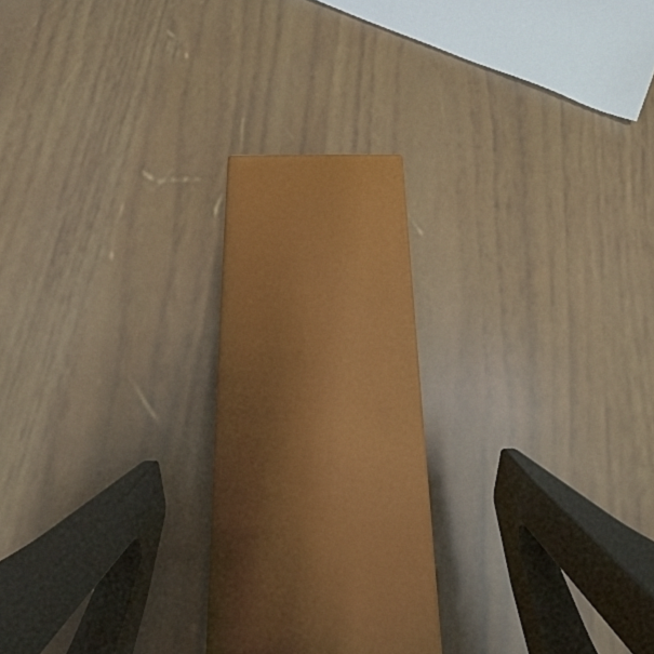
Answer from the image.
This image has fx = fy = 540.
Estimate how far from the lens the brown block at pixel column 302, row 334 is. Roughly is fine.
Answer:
That's 10 cm.
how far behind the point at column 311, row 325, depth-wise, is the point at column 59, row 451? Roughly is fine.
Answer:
That's about 5 cm.
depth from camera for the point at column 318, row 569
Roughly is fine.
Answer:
Depth: 9 cm.
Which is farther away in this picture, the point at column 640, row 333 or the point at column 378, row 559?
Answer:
The point at column 640, row 333 is farther.
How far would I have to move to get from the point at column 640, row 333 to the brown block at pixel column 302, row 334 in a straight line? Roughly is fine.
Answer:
The distance is about 11 cm.
